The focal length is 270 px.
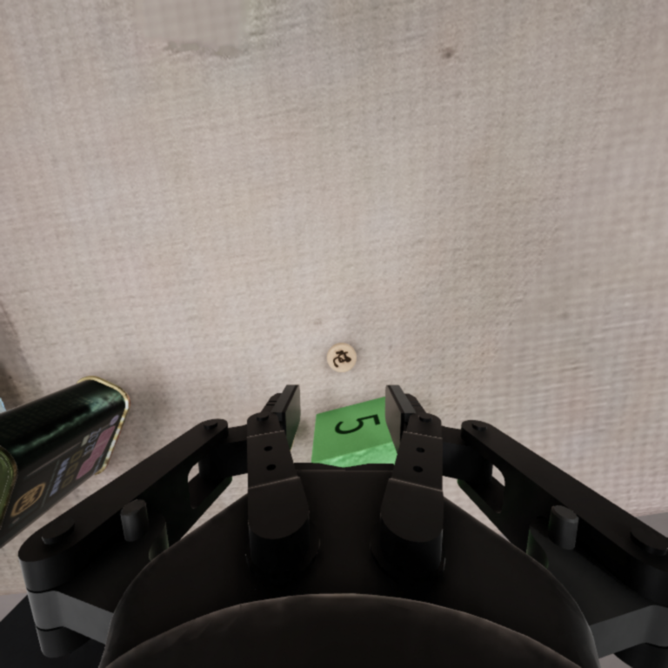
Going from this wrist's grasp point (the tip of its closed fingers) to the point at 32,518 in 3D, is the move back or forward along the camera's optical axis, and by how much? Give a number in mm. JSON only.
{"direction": "forward", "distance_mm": 40}

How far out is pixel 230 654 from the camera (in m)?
0.021

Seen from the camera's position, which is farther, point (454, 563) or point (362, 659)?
point (454, 563)

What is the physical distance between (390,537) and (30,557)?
71mm

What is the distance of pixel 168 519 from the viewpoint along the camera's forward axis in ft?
0.260

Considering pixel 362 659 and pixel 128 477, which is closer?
pixel 362 659

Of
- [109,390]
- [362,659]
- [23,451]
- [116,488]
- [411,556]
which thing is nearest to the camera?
[362,659]

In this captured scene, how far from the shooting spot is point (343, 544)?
0.187 ft

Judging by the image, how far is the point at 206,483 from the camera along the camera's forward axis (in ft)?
0.333

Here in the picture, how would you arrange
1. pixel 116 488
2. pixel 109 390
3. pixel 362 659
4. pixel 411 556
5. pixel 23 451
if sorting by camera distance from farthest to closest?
pixel 109 390, pixel 23 451, pixel 116 488, pixel 411 556, pixel 362 659

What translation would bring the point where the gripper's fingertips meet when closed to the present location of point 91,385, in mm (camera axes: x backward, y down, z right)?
(-77, 4, -207)

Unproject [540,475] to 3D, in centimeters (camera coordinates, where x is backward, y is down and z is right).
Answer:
(-7.6, 3.9, 5.7)

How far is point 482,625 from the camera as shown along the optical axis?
24 mm

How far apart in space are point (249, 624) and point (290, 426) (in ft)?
0.356

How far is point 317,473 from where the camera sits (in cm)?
7.9

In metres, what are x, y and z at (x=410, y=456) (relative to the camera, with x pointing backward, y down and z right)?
(-0.077, 0.034, 0.022)

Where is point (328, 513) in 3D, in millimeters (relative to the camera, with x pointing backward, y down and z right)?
(-65, 43, -1)

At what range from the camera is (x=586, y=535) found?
61mm

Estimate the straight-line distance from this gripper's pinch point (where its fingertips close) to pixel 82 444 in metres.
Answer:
0.206

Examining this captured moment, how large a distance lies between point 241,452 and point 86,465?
8.51 inches

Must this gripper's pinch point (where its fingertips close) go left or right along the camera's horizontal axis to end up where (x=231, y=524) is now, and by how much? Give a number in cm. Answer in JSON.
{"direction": "left", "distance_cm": 2.8}

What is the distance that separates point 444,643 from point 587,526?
0.065 m

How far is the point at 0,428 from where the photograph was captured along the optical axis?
0.163 m

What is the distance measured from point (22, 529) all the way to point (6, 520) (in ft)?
0.088

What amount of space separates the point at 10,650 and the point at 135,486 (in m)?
0.590

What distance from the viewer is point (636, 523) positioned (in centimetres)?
6.0

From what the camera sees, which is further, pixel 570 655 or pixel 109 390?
pixel 109 390
